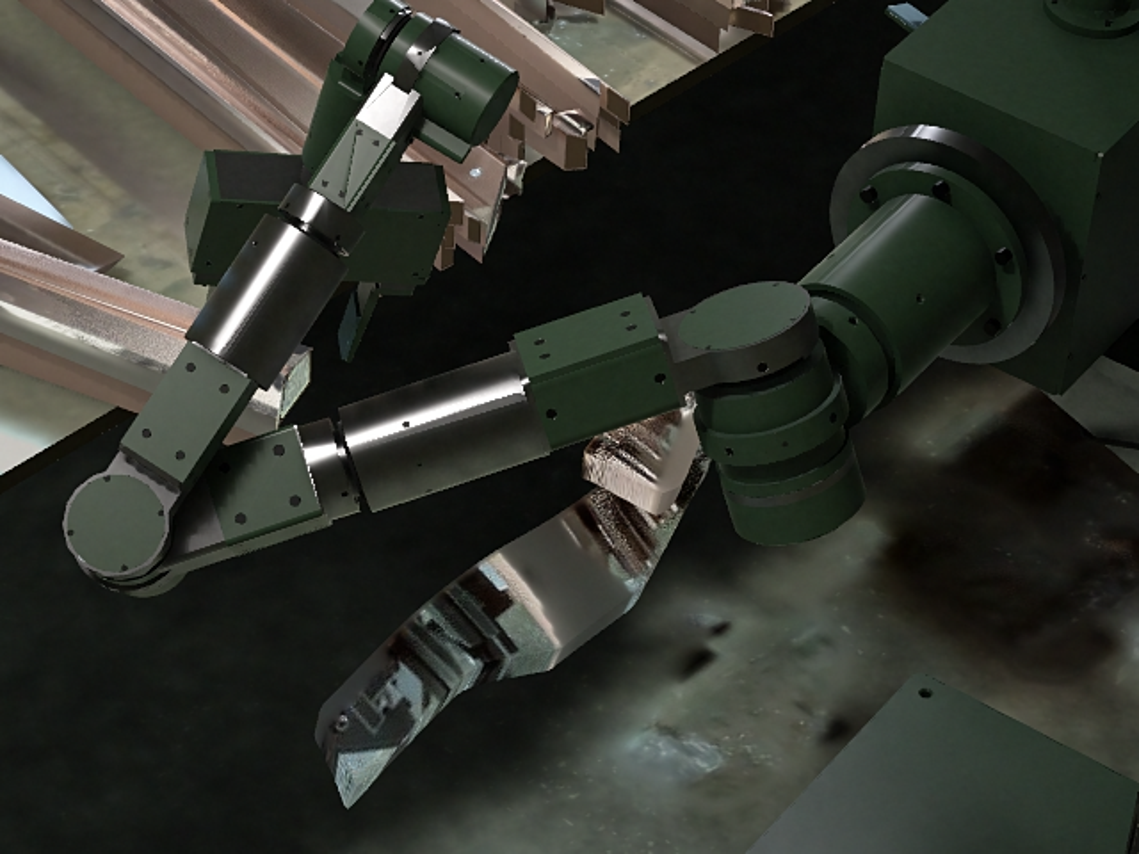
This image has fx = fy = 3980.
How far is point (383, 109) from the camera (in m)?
2.360
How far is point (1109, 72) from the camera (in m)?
2.539
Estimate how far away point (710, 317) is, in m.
2.398
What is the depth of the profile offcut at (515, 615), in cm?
351.0
